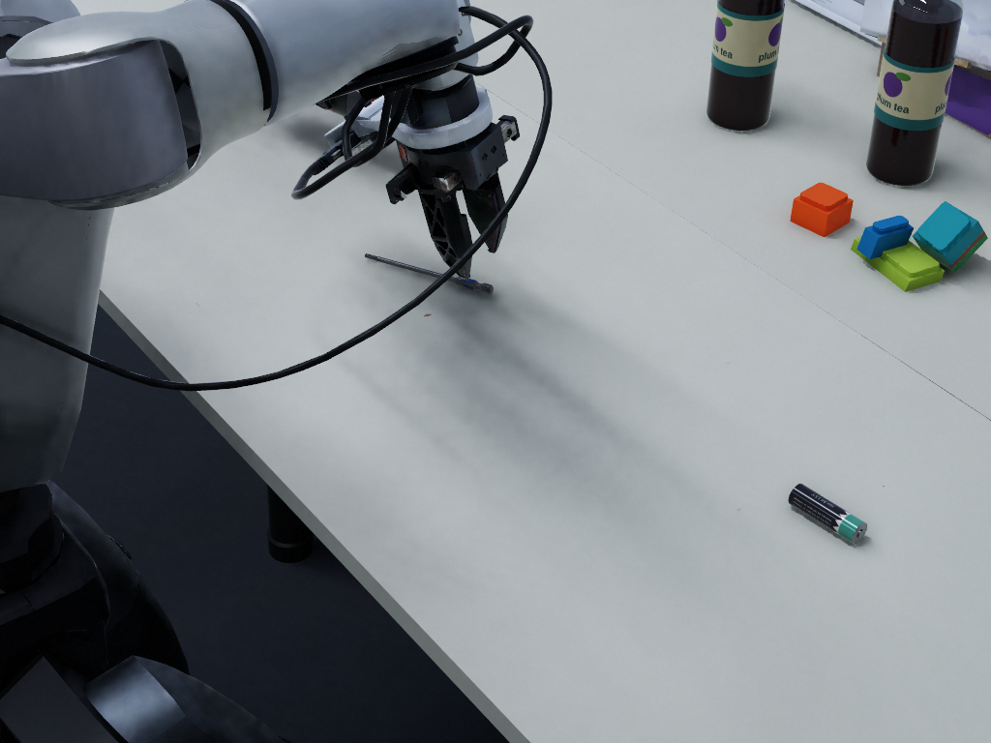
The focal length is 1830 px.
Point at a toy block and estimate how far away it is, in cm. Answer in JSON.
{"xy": [898, 255], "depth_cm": 129.8}
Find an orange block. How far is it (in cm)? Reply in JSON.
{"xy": [825, 211], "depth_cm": 133.6}
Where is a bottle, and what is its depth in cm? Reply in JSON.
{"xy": [905, 97], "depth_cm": 136.3}
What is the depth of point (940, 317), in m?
1.261
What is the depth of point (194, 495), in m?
2.289
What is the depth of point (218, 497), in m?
2.288
